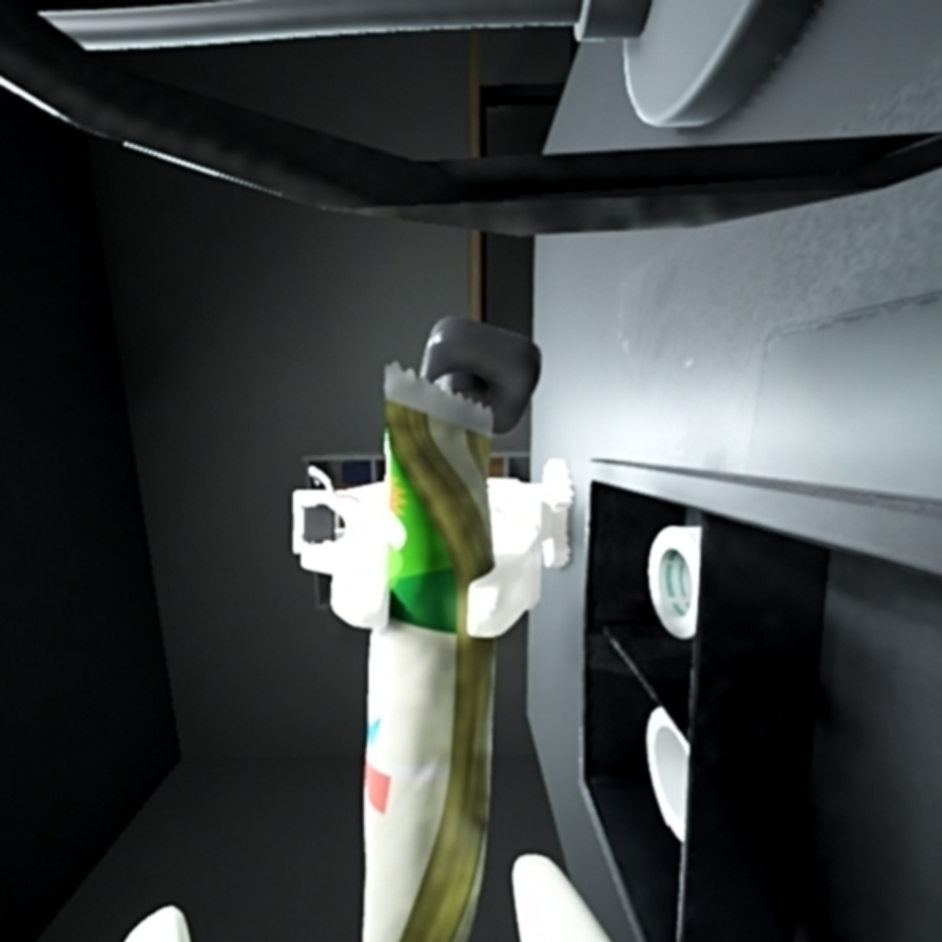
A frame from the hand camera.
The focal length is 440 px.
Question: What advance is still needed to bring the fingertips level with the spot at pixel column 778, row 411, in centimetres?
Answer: 8.6 cm more.

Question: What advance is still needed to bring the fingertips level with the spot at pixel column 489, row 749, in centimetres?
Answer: 1.6 cm more.

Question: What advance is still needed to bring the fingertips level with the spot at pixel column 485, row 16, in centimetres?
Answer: 18.4 cm more.

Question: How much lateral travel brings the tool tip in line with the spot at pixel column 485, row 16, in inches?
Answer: Roughly 0.7 in to the right.

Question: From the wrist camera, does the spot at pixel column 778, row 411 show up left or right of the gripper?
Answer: Right, as far as I can tell.

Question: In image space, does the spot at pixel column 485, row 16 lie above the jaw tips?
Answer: Yes.

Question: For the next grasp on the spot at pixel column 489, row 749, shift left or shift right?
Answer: Confirmed: right.

